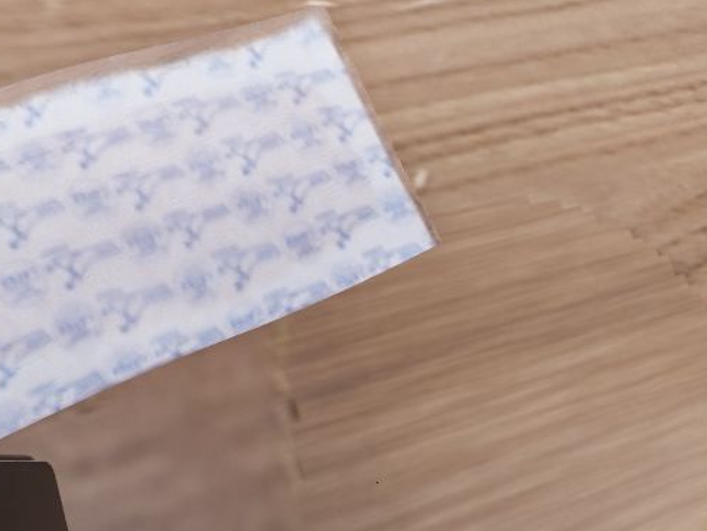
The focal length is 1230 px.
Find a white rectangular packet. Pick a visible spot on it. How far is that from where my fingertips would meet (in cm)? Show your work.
Where the fingertips would meet: at (489, 511), depth ≈ 9.4 cm
White rectangular packet: at (87, 201), depth ≈ 27.0 cm
Forward = object depth − fingertip depth = 27.0 − 9.4 = 17.6 cm
Right of the fingertips ≈ -8.9 cm
Down from the fingertips ≈ -2.4 cm
Total distance = √(forward² + right² + down²) = √(17.6² + (-8.9)² + (-2.4)²) = 19.9 cm
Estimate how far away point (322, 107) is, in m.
0.308
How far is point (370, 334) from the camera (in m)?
0.295
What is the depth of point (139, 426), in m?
0.262
